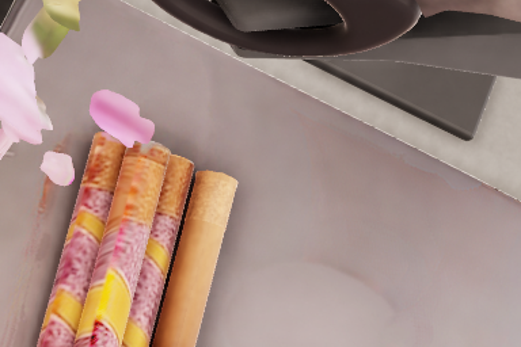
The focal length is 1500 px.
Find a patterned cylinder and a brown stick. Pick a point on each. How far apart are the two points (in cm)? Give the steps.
Patterned cylinder: at (97, 316), depth ≈ 60.3 cm
Brown stick: at (187, 300), depth ≈ 62.9 cm
Difference in the image plane ≈ 3.4 cm
Depth difference = 62.9 - 60.3 = 2.6 cm
Total distance = sqrt(difference in the image plane^2 + depth difference^2) = sqrt(3.4^2 + 2.6^2) = 4.3 cm
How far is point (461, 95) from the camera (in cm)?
103.3
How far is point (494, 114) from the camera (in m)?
1.045
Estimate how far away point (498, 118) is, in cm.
104.6
